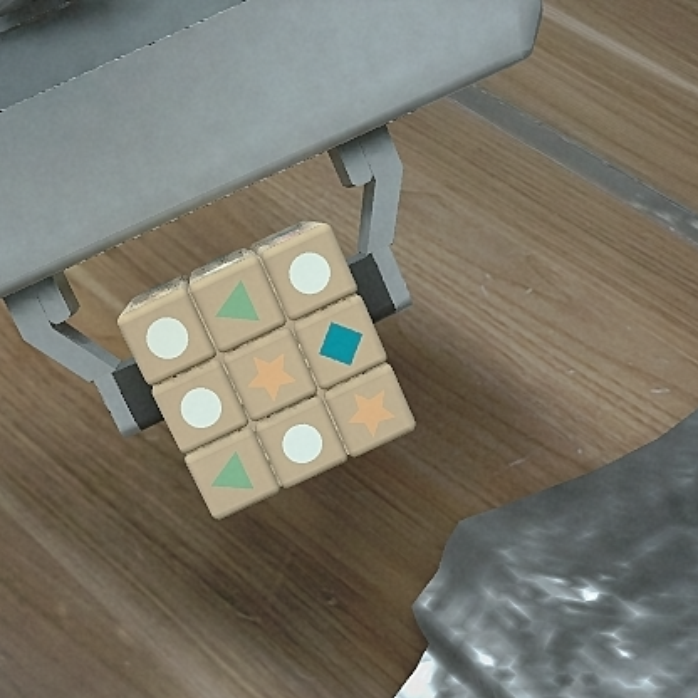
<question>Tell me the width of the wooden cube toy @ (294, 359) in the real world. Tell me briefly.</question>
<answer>0.056 metres wide.</answer>
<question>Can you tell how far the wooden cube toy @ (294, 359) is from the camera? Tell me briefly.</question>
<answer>Roughly 0.257 metres from the viewpoint.</answer>
